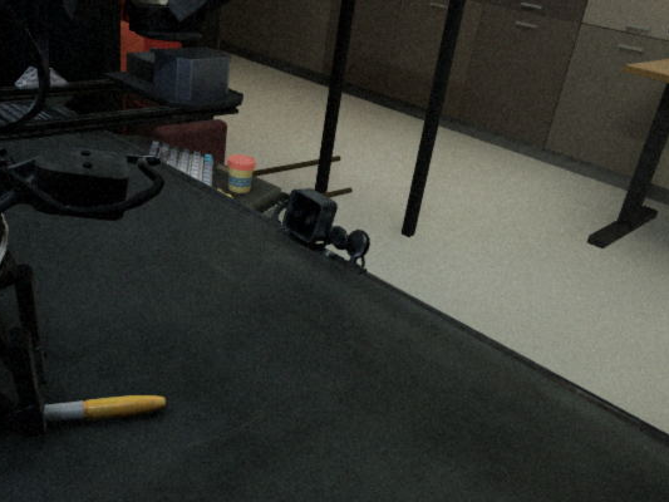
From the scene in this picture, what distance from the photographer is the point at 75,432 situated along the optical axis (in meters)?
0.43

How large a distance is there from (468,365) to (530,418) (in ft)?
0.23

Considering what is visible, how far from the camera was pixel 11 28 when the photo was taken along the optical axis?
1.02m

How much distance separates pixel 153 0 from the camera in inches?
39.85

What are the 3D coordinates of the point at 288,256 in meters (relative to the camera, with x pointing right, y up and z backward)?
(-0.048, -0.006, -0.691)

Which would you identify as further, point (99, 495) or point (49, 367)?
point (49, 367)

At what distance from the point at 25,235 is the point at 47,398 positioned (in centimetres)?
25.3

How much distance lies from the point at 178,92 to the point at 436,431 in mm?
765

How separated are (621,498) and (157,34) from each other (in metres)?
0.86

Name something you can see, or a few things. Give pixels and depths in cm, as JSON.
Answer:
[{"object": "pen cap", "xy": [103, 408], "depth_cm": 43.5}, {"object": "lidded container", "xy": [242, 176], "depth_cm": 109.6}]

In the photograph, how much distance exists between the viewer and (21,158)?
822mm

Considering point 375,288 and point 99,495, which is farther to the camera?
point 375,288

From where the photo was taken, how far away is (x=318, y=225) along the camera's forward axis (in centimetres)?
69.4

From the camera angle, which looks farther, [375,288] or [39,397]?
[375,288]

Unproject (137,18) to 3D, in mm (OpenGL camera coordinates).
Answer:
(-292, 345, -993)

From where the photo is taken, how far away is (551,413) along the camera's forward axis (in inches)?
20.52

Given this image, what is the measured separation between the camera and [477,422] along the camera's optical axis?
49.8 centimetres

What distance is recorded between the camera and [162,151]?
3.821 feet
